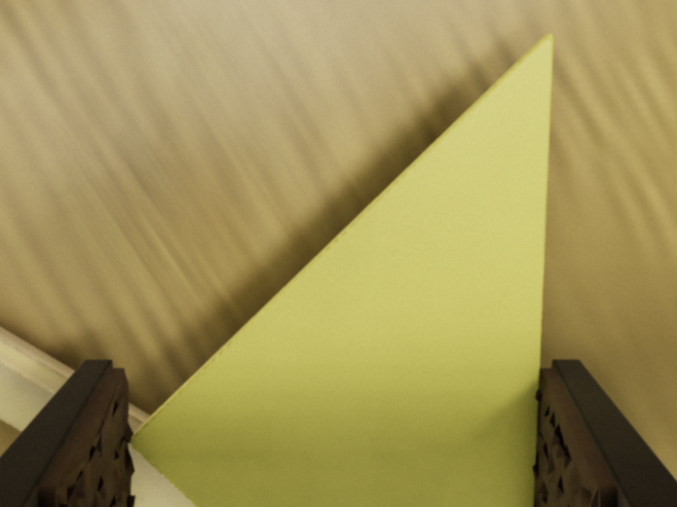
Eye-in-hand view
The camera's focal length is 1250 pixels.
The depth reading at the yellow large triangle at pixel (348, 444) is seven inches.
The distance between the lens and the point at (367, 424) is seven inches.
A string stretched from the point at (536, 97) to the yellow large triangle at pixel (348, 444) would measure two inches.
